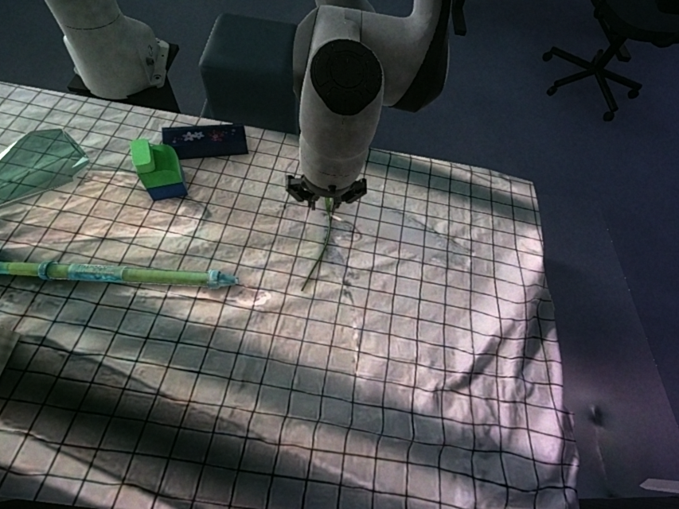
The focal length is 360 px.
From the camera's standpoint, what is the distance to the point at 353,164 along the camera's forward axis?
1.441 feet

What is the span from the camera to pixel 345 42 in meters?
0.337

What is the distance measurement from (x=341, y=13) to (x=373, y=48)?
5.2cm

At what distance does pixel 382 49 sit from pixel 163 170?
43.6cm

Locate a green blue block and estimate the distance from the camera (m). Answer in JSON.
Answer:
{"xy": [162, 163], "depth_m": 0.641}

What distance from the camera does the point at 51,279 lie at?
596 mm

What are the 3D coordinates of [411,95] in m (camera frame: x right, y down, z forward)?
(0.085, -0.188, 0.417)

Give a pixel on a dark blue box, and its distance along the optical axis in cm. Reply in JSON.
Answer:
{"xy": [228, 141], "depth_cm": 72.9}

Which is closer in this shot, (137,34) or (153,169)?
(153,169)

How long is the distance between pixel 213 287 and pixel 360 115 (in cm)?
39.5

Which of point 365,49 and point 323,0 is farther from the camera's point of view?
point 323,0

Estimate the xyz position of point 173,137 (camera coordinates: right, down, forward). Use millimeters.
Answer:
(-326, -229, 722)

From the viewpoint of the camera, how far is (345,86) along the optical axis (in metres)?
0.333

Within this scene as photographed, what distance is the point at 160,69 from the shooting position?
33.35 inches

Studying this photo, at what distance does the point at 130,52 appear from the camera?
2.476 feet

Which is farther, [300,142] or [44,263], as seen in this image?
[44,263]

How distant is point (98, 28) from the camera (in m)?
0.693

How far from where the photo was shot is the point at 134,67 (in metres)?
0.776

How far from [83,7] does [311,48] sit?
0.550 m
